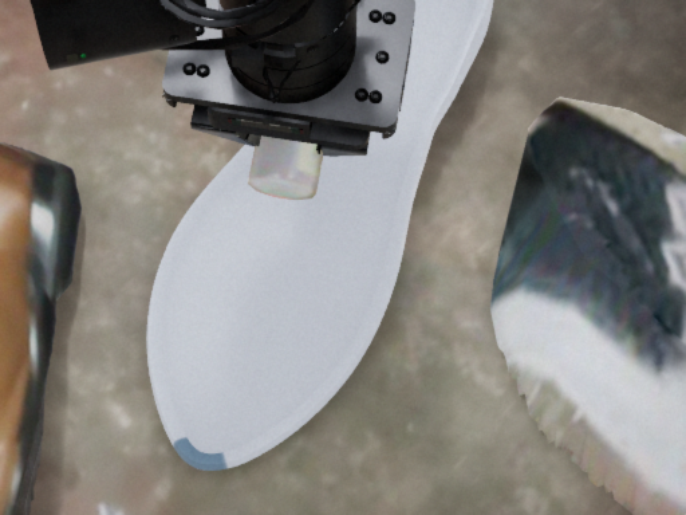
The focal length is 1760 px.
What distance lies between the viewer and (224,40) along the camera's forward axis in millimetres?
677

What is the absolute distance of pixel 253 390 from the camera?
895mm

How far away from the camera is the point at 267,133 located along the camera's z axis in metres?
0.77

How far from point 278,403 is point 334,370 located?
0.03 meters

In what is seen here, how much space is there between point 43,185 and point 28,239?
0.138ft

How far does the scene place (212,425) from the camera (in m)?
0.89

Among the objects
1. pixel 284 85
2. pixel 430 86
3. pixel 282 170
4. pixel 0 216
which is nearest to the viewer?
pixel 284 85

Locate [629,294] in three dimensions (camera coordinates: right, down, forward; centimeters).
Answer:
(13.5, 1.7, 83.5)

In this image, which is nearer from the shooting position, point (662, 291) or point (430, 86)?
point (662, 291)

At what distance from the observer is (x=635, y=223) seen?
839mm

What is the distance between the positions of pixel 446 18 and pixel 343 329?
0.18 m

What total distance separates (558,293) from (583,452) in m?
0.09

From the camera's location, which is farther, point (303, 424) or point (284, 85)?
point (303, 424)

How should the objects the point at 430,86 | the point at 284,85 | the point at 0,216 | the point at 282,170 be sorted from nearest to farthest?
the point at 284,85 → the point at 282,170 → the point at 0,216 → the point at 430,86

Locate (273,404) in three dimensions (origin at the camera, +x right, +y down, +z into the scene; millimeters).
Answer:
(-35, 74, 892)

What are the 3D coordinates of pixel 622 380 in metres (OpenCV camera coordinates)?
(0.135, 0.059, 0.855)

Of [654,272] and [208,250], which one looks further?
[208,250]

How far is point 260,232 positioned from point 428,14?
0.15 m

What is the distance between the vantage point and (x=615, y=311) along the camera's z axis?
84.3 cm

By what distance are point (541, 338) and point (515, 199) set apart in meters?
0.07

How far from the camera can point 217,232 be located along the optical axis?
3.023 ft

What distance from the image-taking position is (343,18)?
0.70 metres

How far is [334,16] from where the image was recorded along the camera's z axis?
0.69 meters
